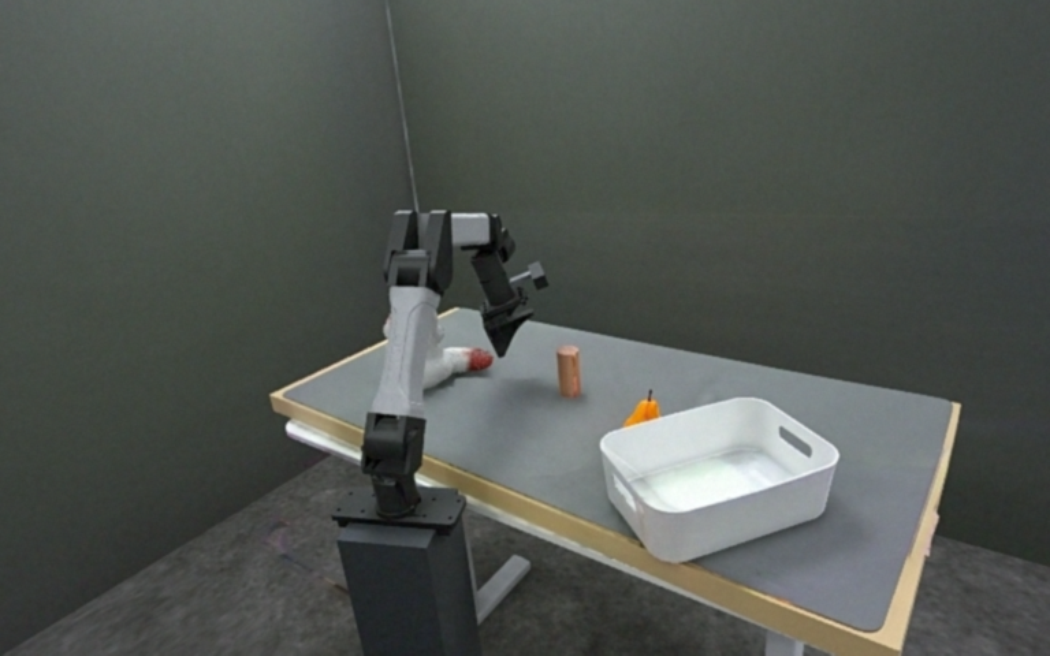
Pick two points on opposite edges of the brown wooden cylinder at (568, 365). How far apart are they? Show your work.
Actual size ≈ 10.4 cm
Opposite edges: (567, 345), (570, 397)
Size in pixels = √((570 - 567)² + (397 - 345)²) = 52 px
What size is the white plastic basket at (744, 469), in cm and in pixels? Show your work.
Actual size ≈ 31.4 cm
Opposite edges: (615, 506), (829, 443)
Size in pixels = √((829 - 615)² + (506 - 443)²) = 223 px
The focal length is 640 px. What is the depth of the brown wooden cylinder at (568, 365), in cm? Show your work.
Distance = focal length · actual size / size in pixels = 640 · 10.4 / 52 = 128.0 cm
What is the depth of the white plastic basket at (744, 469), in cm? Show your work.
Distance = focal length · actual size / size in pixels = 640 · 31.4 / 223 = 90.1 cm
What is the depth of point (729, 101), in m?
1.830
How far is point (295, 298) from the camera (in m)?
2.384
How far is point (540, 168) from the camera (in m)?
2.289
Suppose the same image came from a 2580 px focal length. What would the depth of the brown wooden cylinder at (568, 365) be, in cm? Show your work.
Distance = focal length · actual size / size in pixels = 2580 · 10.4 / 52 = 516.0 cm
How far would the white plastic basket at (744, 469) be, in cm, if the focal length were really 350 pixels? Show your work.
Distance = focal length · actual size / size in pixels = 350 · 31.4 / 223 = 49.3 cm
